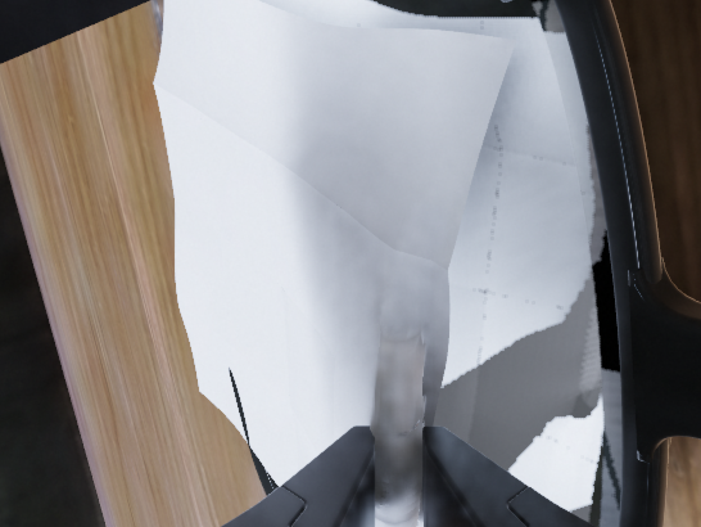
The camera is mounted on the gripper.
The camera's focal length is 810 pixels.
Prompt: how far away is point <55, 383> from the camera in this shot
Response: Roughly 595 millimeters.

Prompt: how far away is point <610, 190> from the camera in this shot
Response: Roughly 139 millimeters.

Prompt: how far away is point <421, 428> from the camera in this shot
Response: Roughly 142 millimeters.

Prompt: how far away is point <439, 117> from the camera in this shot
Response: Roughly 140 millimeters.

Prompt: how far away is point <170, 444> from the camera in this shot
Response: Roughly 481 millimeters.

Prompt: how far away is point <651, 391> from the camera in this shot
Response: Roughly 142 millimeters.

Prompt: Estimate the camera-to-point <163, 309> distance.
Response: The camera is 437 millimeters from point <163, 309>.

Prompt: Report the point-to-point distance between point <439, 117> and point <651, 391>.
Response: Roughly 62 millimeters.

